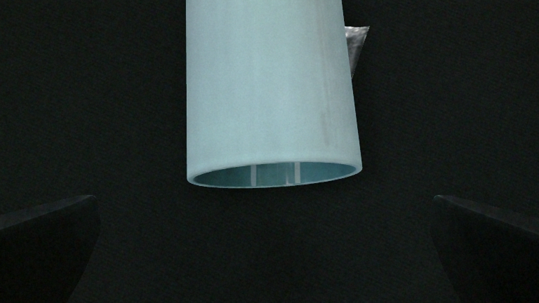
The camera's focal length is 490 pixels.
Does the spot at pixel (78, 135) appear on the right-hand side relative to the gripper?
No
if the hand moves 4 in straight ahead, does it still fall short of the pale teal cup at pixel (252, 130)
No
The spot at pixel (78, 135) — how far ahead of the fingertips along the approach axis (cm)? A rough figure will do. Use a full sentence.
The remaining forward travel before the fingers are even with the spot at pixel (78, 135) is 12 cm.
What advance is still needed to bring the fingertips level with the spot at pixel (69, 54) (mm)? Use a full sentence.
The approach depth from the fingertips to the spot at pixel (69, 54) is about 140 mm.
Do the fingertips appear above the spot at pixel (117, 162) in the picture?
No.
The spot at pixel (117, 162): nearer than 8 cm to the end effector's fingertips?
No
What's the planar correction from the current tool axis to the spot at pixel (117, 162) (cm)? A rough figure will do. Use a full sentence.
To line the gripper up with the spot at pixel (117, 162) in its own frame, it should move 7 cm left and 4 cm down.
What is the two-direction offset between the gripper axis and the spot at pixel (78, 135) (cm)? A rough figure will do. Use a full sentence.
To line the gripper up with the spot at pixel (78, 135) in its own frame, it should move 9 cm left and 3 cm down.
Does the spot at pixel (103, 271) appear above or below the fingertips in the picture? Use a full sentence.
The spot at pixel (103, 271) appears below the fingertips in the picture.
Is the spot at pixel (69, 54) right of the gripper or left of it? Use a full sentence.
To bring the tool in line with the spot at pixel (69, 54), nudge it left.
